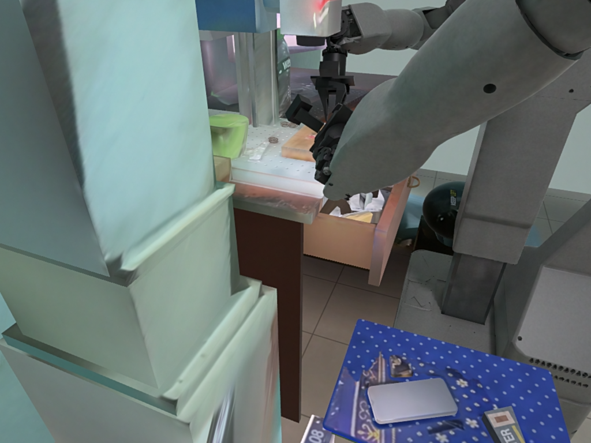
the small dark patterned block at 397,363 distance from viewpoint - 31.9 inches
the silver-grey rounded slab at 381,397 z distance from camera - 29.3 inches
the silver-grey rounded slab at 381,397 ↔ the dark grey filter box at 503,425 distance - 8.3 inches
the dark grey filter box at 503,425 camera range - 26.9 inches
camera depth of point 503,256 - 38.9 inches
point 414,143 camera range - 17.2 inches
depth reading for point 543,301 - 37.9 inches
point 518,53 distance to camera - 12.2 inches
